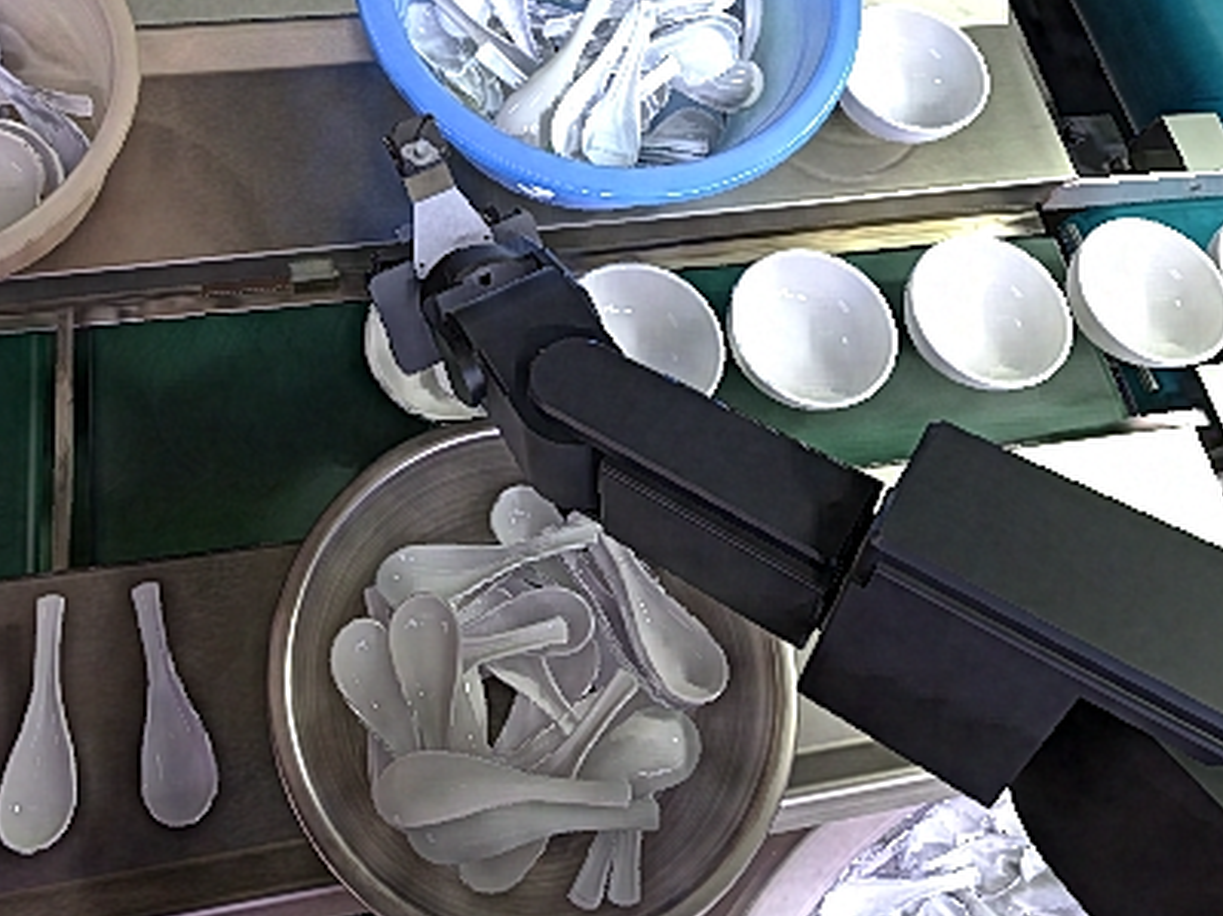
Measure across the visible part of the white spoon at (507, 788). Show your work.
Physical span ≈ 12.4 cm
Edge pixels: (374, 788), (631, 788)
Apparent span = 631 − 374 = 257 px
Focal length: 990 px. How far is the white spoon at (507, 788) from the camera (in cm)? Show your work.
Distance from the camera = focal length × physical span ÷ apparent span = 990 × 12.4 ÷ 257 = 47.8 cm
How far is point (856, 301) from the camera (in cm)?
70.1
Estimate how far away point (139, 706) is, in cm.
53.9
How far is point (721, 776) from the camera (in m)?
0.493
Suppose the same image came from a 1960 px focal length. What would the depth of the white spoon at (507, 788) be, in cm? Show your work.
Distance from the camera = focal length × physical span ÷ apparent span = 1960 × 12.4 ÷ 257 = 94.6 cm
